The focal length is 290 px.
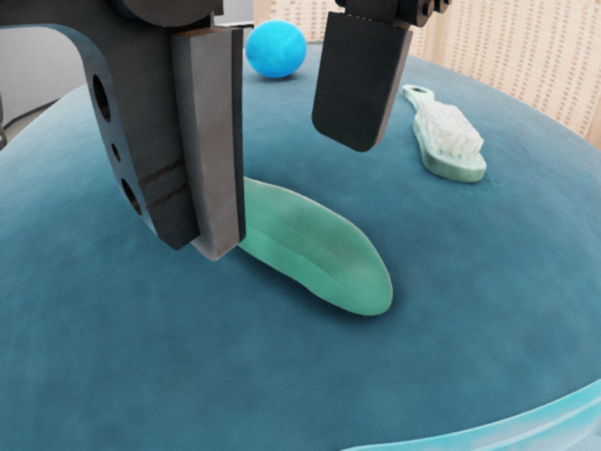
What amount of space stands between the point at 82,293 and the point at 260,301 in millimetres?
62

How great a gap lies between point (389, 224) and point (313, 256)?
0.044m

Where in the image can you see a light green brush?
(434, 130)

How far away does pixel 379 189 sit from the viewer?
0.394ft

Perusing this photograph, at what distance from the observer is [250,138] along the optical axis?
0.158 metres

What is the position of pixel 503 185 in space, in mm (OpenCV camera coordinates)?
(110, -22, 129)

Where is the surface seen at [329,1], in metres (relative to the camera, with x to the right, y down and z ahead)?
(0.060, -0.473, 0.480)

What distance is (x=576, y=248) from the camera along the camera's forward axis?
0.092 meters

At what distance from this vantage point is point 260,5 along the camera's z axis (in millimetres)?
452

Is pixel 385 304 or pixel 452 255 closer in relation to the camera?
pixel 385 304

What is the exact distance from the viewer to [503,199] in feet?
0.389

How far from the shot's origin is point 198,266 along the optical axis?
8.7 cm

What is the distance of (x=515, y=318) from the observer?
0.232 ft

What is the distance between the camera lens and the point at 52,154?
0.530 feet

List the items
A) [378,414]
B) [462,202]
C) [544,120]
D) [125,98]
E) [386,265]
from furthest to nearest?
[544,120]
[462,202]
[386,265]
[378,414]
[125,98]

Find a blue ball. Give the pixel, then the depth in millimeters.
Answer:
(272, 37), 225 millimeters

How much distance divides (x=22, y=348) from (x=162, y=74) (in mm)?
100

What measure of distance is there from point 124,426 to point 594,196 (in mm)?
274
